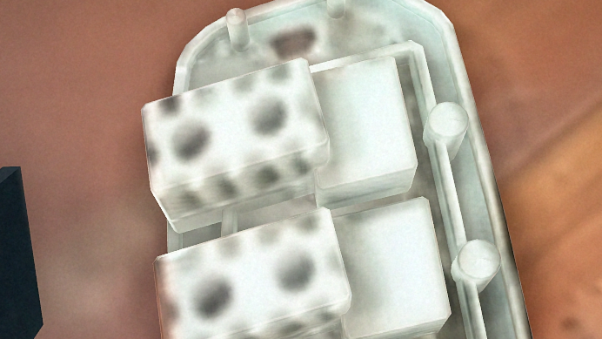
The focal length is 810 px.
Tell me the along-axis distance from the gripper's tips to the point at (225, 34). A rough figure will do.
roughly 4 centimetres

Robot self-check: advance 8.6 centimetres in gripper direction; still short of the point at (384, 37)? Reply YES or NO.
NO

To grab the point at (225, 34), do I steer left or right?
left

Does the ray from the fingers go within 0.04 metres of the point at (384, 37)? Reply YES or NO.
YES

